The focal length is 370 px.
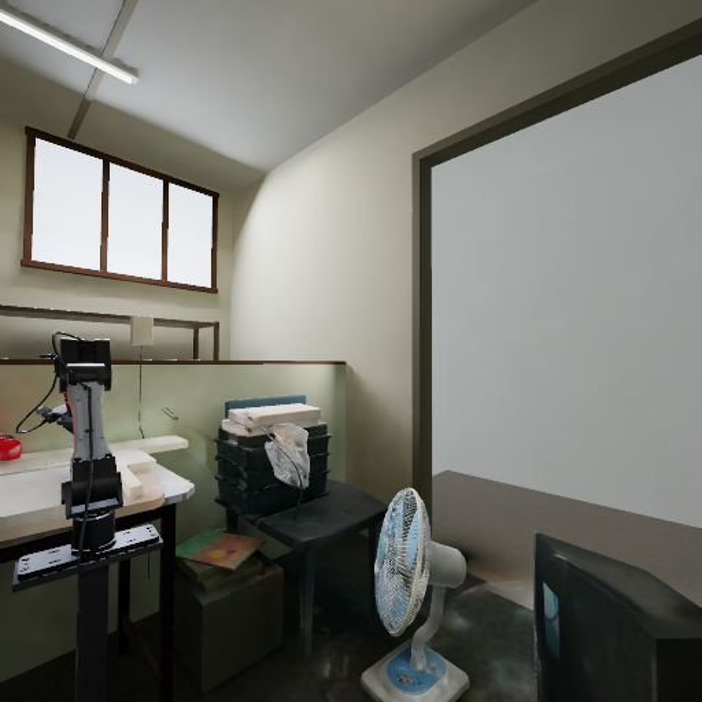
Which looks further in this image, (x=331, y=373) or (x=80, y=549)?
(x=331, y=373)

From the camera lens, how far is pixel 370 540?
1464 millimetres

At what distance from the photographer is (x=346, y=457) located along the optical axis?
2.229 metres

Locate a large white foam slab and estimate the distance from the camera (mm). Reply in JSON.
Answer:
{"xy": [129, 457], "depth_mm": 1133}

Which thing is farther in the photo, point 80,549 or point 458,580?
point 458,580

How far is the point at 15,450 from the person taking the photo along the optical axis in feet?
3.588

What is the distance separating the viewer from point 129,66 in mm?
1870

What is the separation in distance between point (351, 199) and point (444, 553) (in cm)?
193.9

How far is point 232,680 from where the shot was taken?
1145 millimetres

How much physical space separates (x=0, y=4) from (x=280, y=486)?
91.74 inches

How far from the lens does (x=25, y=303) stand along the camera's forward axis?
2.282 m

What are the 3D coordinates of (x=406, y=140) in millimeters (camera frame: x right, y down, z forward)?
(300, -1136, 1974)

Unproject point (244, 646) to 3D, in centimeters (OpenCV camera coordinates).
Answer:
(-34.5, 96.0, 118.9)

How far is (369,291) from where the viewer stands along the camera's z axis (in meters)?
2.132

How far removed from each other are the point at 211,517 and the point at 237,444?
18.01 inches

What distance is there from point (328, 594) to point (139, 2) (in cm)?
263.3

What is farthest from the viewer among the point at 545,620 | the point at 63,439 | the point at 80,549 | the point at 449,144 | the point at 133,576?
the point at 449,144

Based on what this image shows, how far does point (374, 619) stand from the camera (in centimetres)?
142.3

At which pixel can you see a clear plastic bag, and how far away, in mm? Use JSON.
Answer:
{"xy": [283, 472], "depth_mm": 1360}
